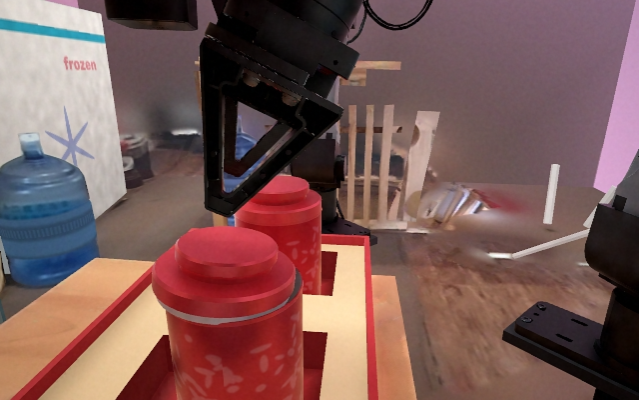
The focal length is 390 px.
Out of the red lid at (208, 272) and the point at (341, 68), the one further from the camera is the red lid at (208, 272).
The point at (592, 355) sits 36.4 cm from the camera.
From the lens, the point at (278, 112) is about 19.0 cm away.
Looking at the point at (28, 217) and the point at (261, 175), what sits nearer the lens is the point at (261, 175).
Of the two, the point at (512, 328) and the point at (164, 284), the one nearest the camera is the point at (164, 284).
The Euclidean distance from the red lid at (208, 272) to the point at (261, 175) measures 7.8 cm.
